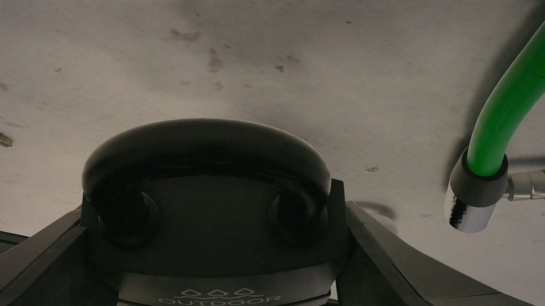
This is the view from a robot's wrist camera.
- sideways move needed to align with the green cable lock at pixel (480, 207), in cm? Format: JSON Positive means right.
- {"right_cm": 10.0}
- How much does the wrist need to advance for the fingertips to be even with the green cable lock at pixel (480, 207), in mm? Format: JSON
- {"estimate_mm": 54}
